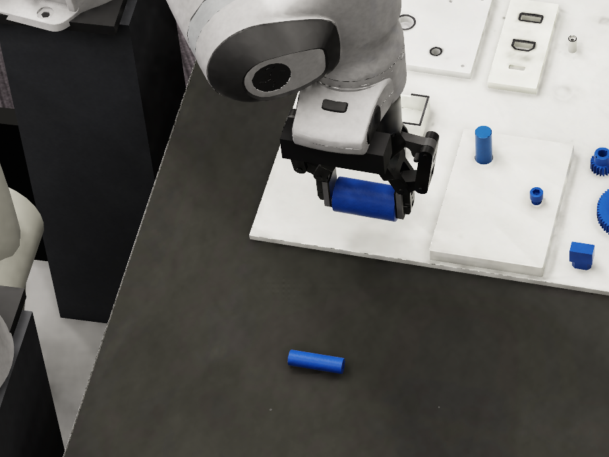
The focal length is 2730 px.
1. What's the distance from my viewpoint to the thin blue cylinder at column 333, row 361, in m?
2.38 metres.
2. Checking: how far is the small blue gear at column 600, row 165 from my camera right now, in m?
2.50 metres.
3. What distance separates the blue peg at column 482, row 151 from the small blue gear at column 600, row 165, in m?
0.11 metres.
